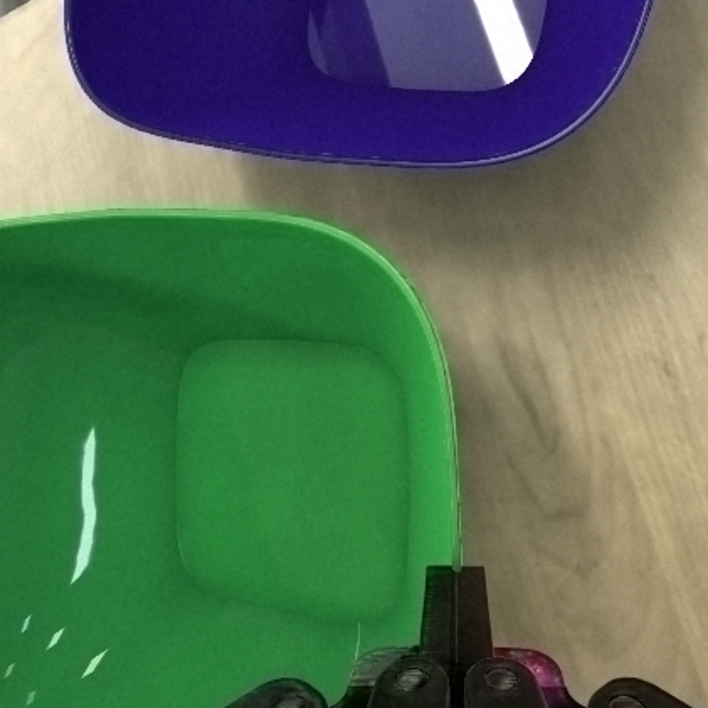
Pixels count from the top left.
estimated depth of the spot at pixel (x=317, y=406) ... 254 millimetres
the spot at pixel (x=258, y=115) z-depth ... 228 millimetres
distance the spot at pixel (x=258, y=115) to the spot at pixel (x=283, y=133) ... 27 millimetres
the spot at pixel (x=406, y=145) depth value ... 190 millimetres
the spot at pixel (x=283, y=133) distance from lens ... 208 millimetres
